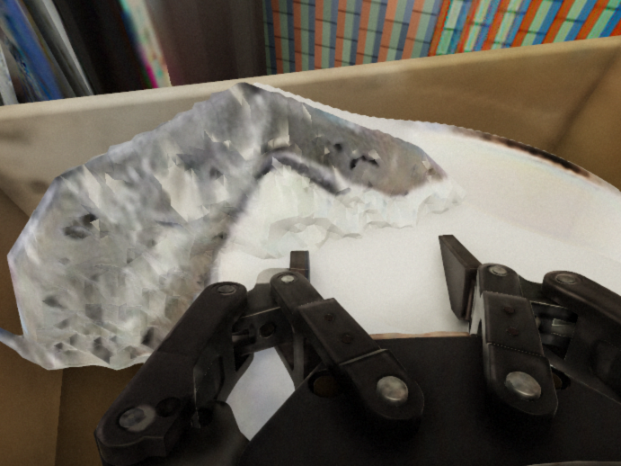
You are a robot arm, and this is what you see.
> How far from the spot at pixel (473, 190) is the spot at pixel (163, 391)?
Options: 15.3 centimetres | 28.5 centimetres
15.3 centimetres
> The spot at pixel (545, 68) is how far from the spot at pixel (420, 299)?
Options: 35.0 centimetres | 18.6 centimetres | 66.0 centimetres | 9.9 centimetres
18.6 centimetres
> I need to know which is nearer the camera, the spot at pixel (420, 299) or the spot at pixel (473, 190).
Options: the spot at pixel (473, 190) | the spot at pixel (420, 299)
the spot at pixel (420, 299)
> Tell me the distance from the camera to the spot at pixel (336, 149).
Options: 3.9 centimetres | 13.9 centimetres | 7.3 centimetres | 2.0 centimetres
13.9 centimetres
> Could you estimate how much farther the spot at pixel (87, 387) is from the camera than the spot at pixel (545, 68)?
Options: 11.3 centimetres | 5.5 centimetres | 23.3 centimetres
5.5 centimetres
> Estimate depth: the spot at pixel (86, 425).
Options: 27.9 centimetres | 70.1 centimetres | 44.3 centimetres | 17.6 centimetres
27.9 centimetres
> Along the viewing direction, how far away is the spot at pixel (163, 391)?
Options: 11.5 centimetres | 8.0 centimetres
8.0 centimetres
